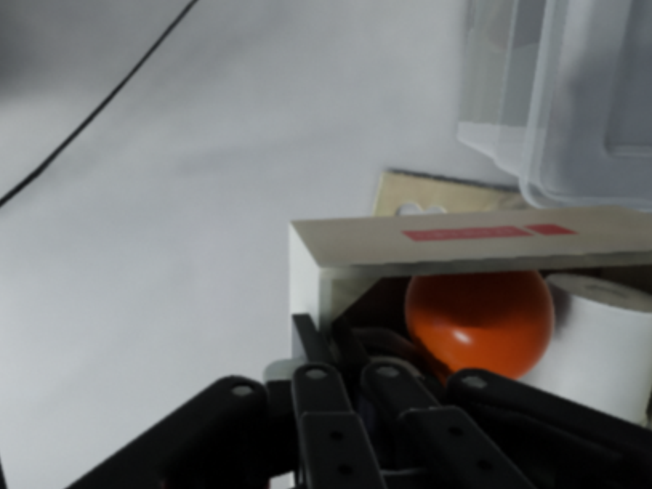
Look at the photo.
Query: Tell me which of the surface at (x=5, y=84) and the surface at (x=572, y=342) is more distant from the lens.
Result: the surface at (x=5, y=84)
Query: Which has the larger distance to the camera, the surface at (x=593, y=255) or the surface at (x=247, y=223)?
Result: the surface at (x=247, y=223)
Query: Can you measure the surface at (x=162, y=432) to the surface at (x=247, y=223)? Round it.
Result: 26 centimetres
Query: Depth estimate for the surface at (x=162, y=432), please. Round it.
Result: 10 centimetres
